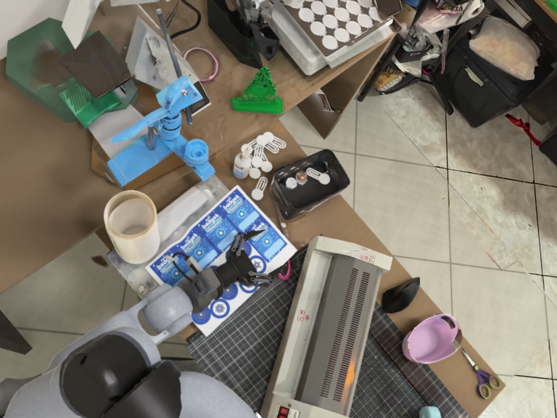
the green ornate stand @ [253, 100] camera distance - 1.43 metres
the lilac plastic tub @ [432, 338] camera distance - 1.37 metres
the bright blue model @ [128, 157] camera distance - 1.21 metres
pixel [262, 407] camera distance - 1.22 metres
pixel [456, 405] camera distance - 1.33 metres
pixel [90, 206] camera distance - 1.29 metres
depth of pixel [243, 125] - 1.44 metres
lens-to-pixel [250, 242] distance - 1.30 metres
